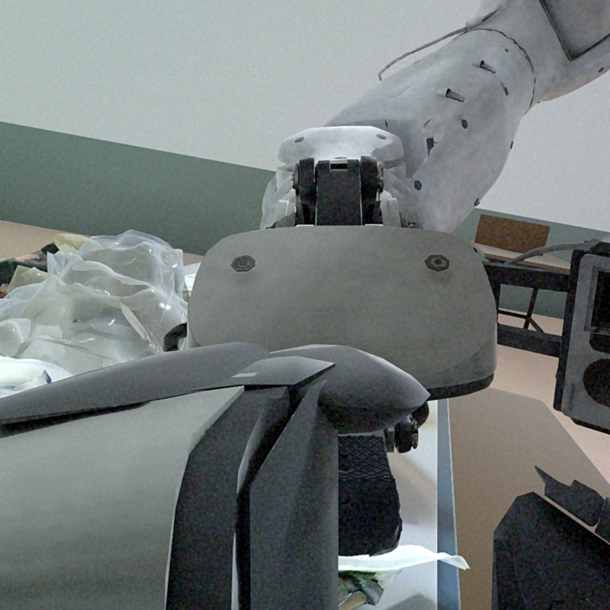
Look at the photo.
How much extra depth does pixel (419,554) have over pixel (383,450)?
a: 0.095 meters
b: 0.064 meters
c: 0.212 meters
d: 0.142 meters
d
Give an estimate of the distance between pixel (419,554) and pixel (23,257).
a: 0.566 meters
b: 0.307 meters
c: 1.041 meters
a
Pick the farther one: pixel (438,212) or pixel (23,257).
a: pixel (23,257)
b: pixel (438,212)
a
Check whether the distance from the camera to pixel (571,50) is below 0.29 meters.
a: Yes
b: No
b
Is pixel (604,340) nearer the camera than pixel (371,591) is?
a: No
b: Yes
b
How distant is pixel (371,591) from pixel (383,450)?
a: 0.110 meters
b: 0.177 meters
b
